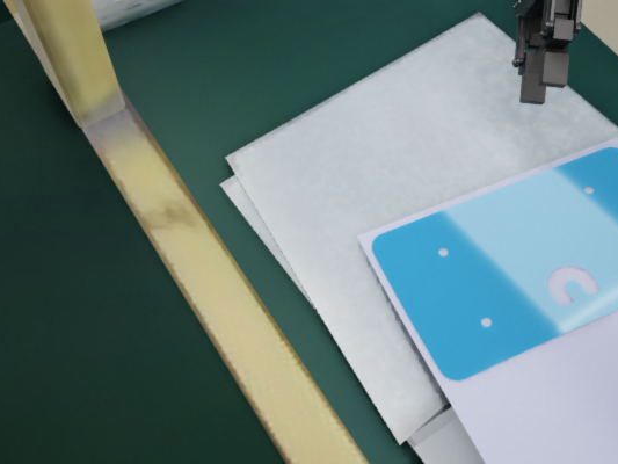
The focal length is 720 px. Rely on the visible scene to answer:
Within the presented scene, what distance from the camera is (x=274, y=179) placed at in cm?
50.7

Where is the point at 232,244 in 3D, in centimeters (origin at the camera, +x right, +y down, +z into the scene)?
(-5.2, 0.8, 48.8)

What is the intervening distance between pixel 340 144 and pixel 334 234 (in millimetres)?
74

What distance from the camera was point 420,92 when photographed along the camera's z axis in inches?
21.46

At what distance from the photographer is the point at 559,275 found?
463 mm

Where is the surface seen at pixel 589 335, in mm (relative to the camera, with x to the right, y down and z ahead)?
(171, 63, 441)

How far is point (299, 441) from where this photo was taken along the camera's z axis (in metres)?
0.426

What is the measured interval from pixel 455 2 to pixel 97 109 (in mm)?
301

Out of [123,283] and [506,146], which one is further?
[506,146]

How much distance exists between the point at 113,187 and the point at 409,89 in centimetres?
23.1

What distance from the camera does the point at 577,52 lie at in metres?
0.572

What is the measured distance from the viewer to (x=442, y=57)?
0.562m

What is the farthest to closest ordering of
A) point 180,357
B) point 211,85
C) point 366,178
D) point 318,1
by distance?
1. point 318,1
2. point 211,85
3. point 366,178
4. point 180,357

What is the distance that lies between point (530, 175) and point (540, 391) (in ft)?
0.516

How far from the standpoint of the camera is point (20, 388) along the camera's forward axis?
444 millimetres

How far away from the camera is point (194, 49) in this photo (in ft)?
1.869

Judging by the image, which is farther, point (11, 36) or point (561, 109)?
point (11, 36)
